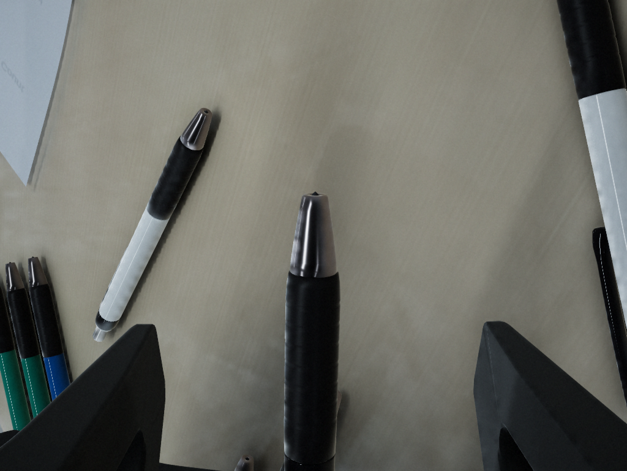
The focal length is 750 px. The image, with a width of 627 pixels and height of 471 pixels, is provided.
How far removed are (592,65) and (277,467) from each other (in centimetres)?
19.3

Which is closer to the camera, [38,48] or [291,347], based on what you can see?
[291,347]

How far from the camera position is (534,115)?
0.632ft

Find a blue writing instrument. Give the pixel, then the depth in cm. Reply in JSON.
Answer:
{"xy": [49, 322], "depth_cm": 39.8}

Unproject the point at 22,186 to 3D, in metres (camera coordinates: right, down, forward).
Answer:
(-0.159, -0.027, 0.408)

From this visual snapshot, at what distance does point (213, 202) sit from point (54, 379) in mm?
170

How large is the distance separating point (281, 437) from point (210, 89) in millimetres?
135

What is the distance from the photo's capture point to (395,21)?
218mm

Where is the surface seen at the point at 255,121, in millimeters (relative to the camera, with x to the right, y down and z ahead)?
(-21, -41, 267)

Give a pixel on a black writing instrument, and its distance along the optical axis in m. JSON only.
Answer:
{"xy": [318, 430], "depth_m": 0.149}

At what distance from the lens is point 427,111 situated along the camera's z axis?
21.5 centimetres

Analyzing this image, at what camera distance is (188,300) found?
0.315 meters

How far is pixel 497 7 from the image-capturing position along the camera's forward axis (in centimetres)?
19.5

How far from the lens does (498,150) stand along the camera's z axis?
0.201 metres

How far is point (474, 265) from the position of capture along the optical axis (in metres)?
0.213

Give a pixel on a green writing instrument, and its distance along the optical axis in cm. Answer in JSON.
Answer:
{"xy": [32, 360], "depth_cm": 42.0}

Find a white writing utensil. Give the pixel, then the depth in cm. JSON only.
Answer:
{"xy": [172, 189], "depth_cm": 29.5}

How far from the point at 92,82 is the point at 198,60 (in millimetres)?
80

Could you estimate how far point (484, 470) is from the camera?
10.7 cm

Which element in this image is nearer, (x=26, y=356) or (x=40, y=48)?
(x=40, y=48)

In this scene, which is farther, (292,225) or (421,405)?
(292,225)
